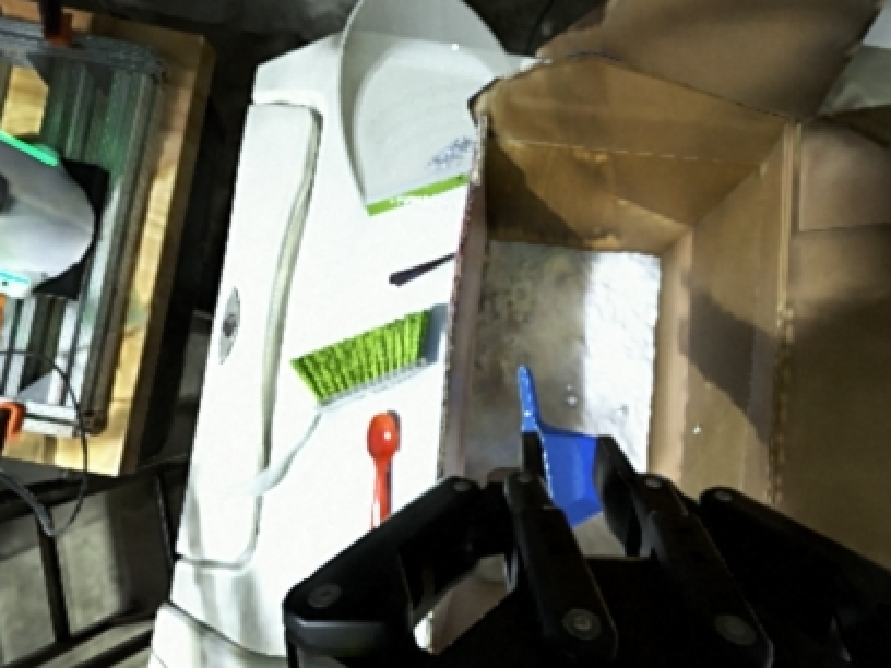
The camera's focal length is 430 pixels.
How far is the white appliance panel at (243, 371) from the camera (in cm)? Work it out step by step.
True span ≈ 53.3 cm
Endpoints: (213, 558), (286, 105)
Span in pixels = √((286 − 213)² + (558 − 105)²) = 459 px
Distance = focal length × true span / span in pixels = 430 × 53.3 / 459 = 49.9 cm
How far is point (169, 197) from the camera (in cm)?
58.2
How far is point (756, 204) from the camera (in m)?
0.231
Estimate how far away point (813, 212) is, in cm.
19.0
